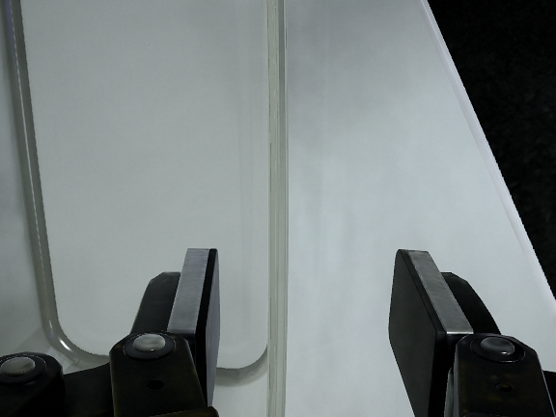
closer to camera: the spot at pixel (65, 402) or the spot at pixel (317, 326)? The spot at pixel (65, 402)
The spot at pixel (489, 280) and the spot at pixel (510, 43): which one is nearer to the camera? The spot at pixel (489, 280)
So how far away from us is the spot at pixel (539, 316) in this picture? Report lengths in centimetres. 22.4 centimeters
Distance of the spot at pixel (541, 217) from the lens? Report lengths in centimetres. 112.4 centimeters
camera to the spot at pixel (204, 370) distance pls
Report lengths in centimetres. 11.5 centimeters
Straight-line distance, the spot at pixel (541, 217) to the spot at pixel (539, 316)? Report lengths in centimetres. 96.1 centimeters
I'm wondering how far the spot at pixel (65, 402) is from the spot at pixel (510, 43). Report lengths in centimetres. 105.3 centimeters
